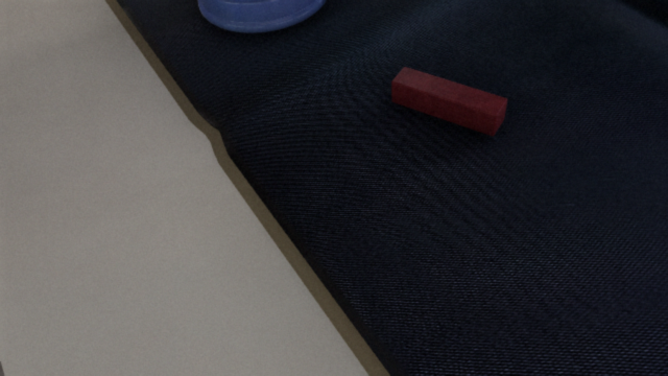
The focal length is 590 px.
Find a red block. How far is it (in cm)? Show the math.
Pixel: (466, 101)
Edge pixels: (392, 81), (503, 118)
Apparent span = sqrt((503 - 392)**2 + (118 - 81)**2) = 117 px
Real span ~ 4.5 cm
Distance = focal length * real span / apparent span = 590 * 4.5 / 117 = 22.7 cm
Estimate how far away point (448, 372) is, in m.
0.17
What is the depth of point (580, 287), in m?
0.18
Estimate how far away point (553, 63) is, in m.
0.25
